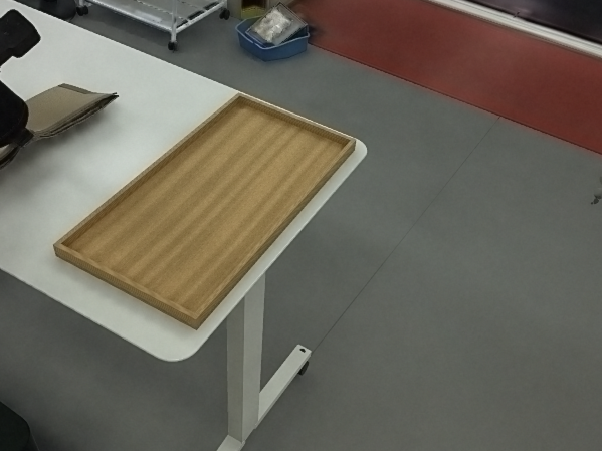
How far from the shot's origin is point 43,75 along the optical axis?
1.376 m

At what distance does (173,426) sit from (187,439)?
0.052 m

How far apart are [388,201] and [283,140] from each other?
3.846 ft

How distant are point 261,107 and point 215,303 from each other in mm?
489

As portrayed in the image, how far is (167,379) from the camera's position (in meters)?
1.798

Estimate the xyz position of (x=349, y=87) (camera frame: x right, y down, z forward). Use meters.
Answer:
(0.207, -0.589, 2.908)

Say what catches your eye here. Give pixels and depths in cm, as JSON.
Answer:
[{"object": "blue bin", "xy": [276, 54], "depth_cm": 300.1}, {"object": "wooden tray wall", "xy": [127, 284], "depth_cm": 97.4}, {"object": "rack", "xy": [174, 8], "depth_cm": 290.0}]

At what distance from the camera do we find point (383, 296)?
81.16 inches

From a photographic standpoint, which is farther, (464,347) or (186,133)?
(464,347)

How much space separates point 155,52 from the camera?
299.9 centimetres

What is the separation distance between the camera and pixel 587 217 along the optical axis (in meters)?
2.402

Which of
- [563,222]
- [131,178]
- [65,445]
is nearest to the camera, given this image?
[131,178]

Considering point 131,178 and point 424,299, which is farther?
point 424,299

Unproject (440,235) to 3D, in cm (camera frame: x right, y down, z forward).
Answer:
(47.2, 3.4, 227.9)

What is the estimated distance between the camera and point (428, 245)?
7.346 ft

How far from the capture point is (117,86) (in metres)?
1.367

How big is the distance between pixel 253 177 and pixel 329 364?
0.843 metres

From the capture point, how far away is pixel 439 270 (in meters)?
2.159
